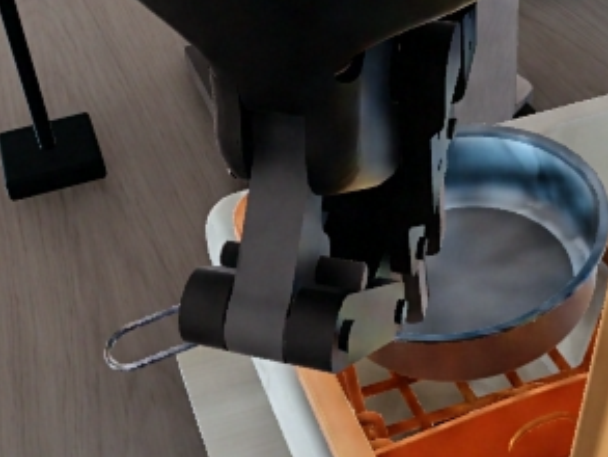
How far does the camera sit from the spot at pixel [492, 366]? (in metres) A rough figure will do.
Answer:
0.29 m
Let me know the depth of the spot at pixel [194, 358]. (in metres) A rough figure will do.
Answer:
0.44 m
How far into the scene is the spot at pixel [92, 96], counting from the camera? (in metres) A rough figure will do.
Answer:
0.63 m
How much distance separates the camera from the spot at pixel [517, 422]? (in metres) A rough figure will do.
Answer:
0.27 m
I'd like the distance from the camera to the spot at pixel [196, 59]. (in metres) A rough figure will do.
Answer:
0.62 m
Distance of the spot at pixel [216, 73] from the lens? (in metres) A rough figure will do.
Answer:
0.13 m
